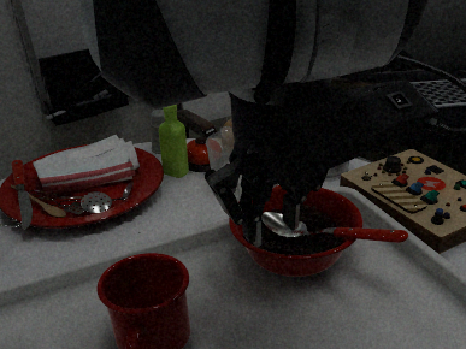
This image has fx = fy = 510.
The physical length of the folded napkin at pixel (66, 167) comes to roughly 162 millimeters.
The Euclidean distance from the red bowl at pixel (325, 258) to the red cup at pixel (142, 311) measures 224 millimeters.
The distance from the spoon at pixel (379, 235) to the folded napkin at pixel (66, 167) is 503 millimeters.
